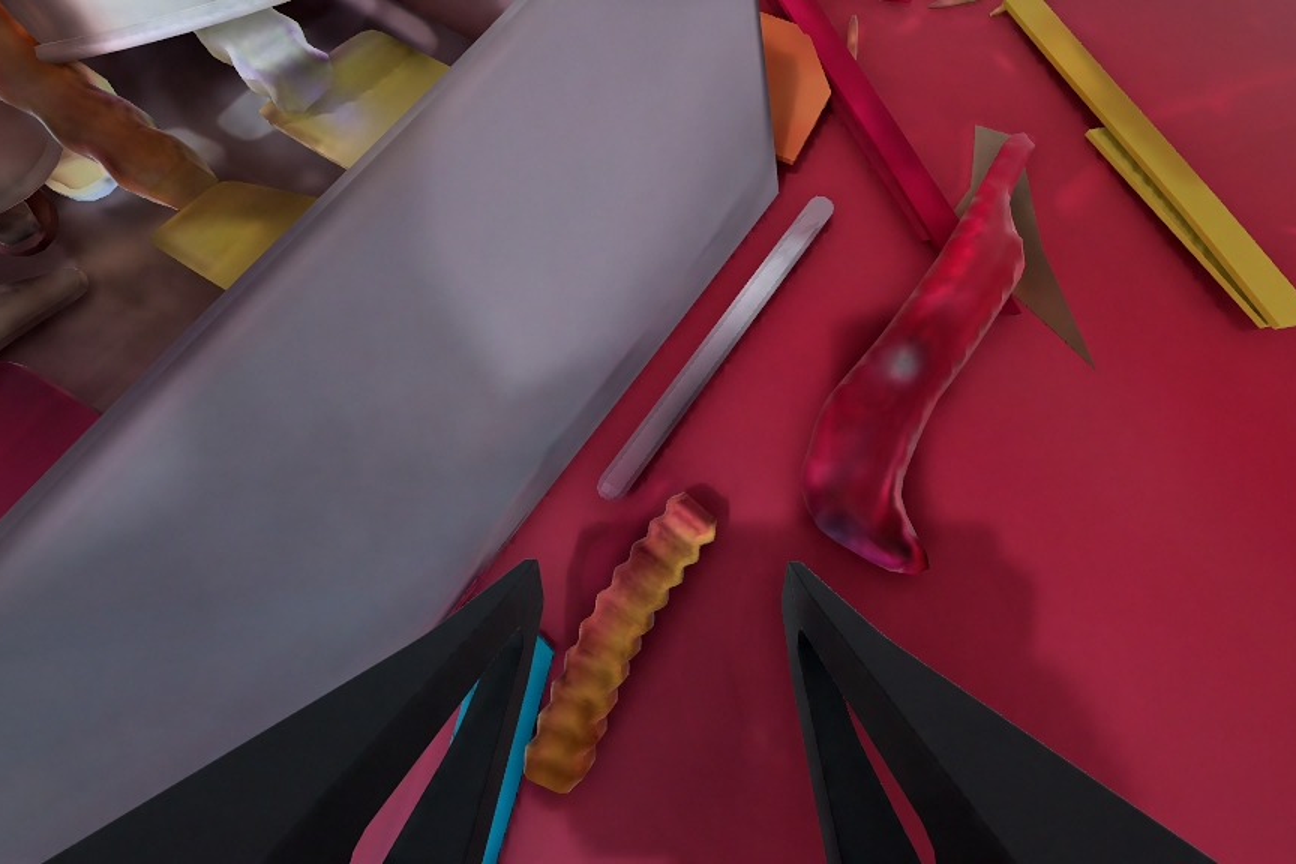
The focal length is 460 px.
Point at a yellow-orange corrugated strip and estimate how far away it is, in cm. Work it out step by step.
Position in the image: (597, 648)
Edges: (581, 622), (637, 652)
Size in the image = √((637 - 581)² + (652 - 622)²) = 64 px
True size ≈ 1.5 cm
Distance = focal length · true size / size in the image = 460 · 1.5 / 64 = 10.8 cm
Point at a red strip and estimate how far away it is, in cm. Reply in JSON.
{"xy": [836, 62], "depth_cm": 15.6}
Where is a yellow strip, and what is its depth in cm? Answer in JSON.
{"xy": [1179, 182], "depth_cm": 14.4}
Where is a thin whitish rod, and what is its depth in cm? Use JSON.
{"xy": [707, 359], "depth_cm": 13.0}
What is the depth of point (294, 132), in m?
0.109
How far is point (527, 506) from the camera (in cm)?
12.3
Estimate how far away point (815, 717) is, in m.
0.088
